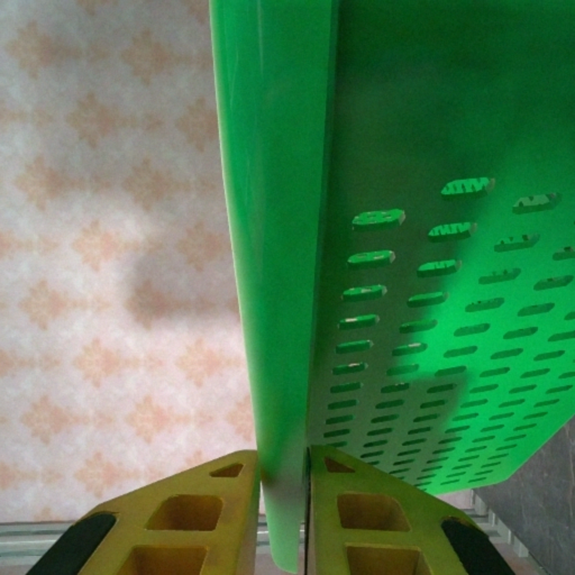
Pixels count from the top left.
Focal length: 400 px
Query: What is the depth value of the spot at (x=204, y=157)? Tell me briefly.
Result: Looks like 47.7 centimetres.
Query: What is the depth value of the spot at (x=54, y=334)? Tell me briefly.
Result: Looks like 48.1 centimetres.
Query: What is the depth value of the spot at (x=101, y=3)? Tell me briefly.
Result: Looks like 45.0 centimetres.
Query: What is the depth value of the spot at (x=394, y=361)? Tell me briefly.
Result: Looks like 8.3 centimetres.
